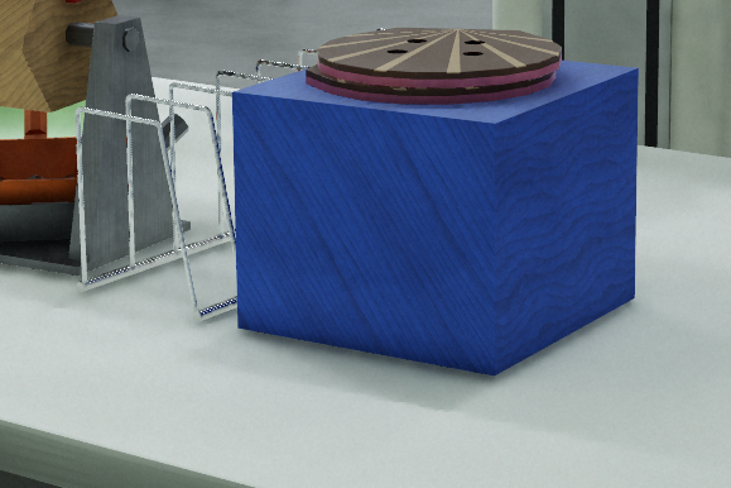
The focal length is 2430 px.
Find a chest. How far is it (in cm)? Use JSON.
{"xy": [380, 273], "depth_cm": 110.6}
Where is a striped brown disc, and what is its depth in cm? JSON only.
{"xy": [393, 58], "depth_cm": 112.6}
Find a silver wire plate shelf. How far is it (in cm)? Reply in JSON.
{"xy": [172, 185], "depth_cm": 116.3}
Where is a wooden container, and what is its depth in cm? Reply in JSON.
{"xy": [54, 29], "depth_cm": 127.5}
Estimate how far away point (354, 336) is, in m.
1.122
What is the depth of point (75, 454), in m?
1.022
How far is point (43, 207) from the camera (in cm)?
128.7
